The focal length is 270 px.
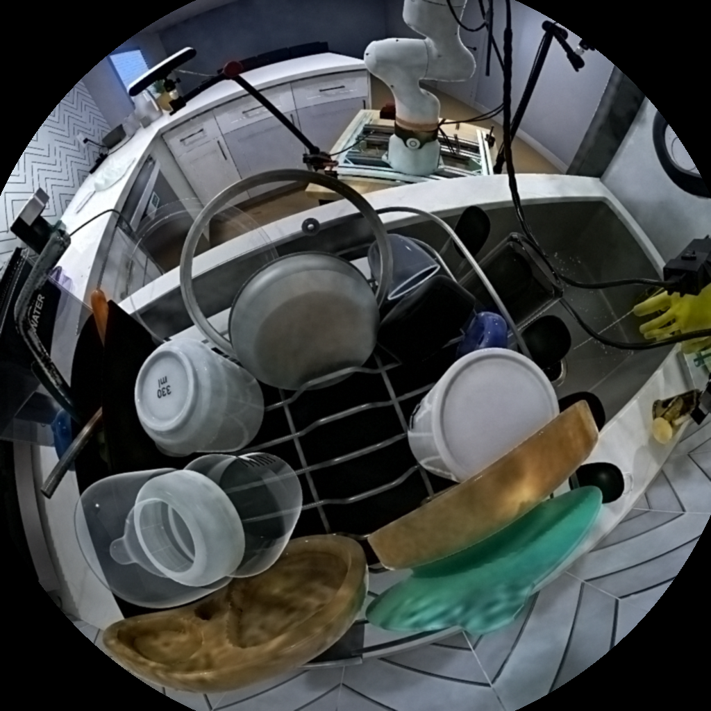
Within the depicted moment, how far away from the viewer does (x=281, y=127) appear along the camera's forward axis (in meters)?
1.175

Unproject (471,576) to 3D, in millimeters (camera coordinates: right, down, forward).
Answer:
(50, 94, 79)

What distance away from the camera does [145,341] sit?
7.72 inches

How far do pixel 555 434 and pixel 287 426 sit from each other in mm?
248

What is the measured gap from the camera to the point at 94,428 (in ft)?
0.409

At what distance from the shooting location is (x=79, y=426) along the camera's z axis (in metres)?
0.130

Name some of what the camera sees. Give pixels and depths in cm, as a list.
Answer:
- round brown wooden dish (448,533): 7.2 cm
- round greyish dish (315,324): 17.9 cm

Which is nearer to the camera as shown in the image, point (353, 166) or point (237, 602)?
point (237, 602)

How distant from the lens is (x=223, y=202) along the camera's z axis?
0.143 meters

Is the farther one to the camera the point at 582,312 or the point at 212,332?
the point at 582,312

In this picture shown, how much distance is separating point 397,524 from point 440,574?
0.049 metres

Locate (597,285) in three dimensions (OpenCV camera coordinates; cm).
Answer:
(20.8, -6.0, 15.9)

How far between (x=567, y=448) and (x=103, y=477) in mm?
298

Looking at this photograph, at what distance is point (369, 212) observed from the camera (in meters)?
0.175

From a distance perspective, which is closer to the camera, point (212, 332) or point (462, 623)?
point (462, 623)

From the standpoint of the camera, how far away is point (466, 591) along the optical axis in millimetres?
71

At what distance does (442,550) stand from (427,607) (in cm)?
3.7

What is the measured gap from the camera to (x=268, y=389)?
286mm
